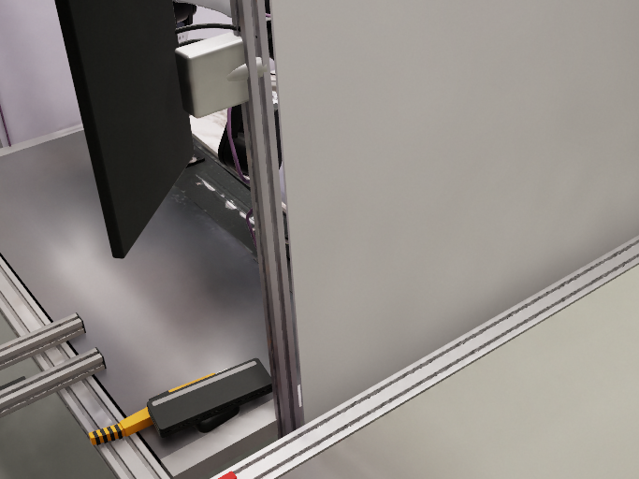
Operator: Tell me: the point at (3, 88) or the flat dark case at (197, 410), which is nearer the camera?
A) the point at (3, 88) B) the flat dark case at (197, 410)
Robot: B
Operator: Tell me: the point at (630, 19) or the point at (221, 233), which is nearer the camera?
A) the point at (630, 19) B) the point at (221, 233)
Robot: A
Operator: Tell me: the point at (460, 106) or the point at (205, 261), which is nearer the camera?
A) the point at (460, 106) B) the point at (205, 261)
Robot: A
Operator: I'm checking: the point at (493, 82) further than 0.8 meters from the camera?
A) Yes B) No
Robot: A
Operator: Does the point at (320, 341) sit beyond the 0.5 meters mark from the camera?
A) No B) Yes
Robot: B
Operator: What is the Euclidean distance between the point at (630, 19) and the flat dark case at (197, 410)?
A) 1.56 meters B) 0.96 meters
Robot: B
